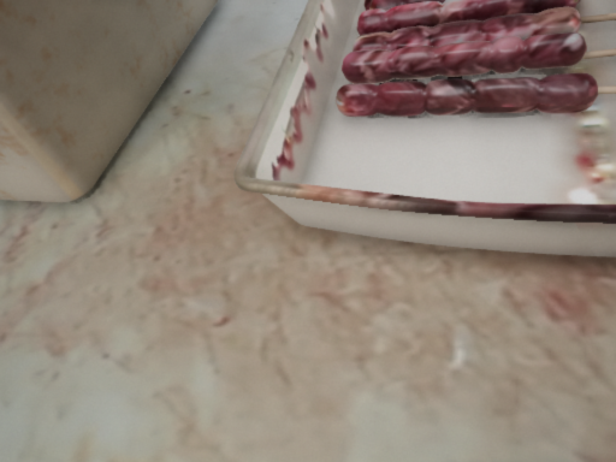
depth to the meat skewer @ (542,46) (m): 0.281
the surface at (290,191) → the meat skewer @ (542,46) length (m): 0.184
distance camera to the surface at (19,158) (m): 0.294
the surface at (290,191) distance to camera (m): 0.218
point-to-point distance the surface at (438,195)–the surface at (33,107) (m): 0.242
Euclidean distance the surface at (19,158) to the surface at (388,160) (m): 0.227
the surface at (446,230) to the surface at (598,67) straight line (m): 0.166
